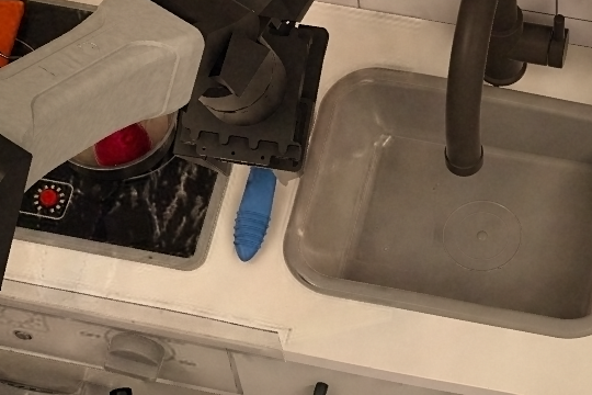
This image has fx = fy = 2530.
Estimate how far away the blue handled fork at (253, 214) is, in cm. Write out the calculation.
Real size ≈ 2.3 cm
Opposite edges: (236, 212), (269, 217)
Size in the image = sqrt((269 - 236)^2 + (217 - 212)^2) = 33 px
Distance = focal length * real size / size in the image = 2530 * 2.3 / 33 = 176.3 cm
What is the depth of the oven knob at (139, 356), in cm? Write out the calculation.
Real size ≈ 4.0 cm
Opposite edges: (107, 348), (162, 363)
Size in the image = sqrt((162 - 107)^2 + (363 - 348)^2) = 57 px
Distance = focal length * real size / size in the image = 2530 * 4.0 / 57 = 177.5 cm
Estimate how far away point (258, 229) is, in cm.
177.5
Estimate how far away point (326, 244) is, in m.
1.818
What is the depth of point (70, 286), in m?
1.779
